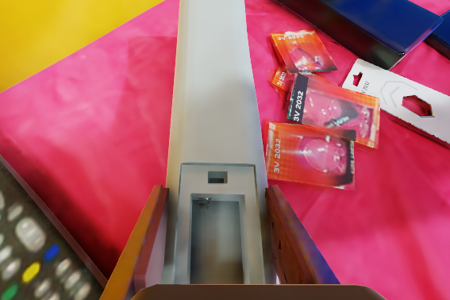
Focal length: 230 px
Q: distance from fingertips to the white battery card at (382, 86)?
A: 17.7 centimeters
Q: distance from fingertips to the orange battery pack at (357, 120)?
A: 12.8 centimeters
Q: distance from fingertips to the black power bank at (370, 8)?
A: 22.1 centimeters
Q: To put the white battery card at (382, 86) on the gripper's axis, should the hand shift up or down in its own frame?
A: up
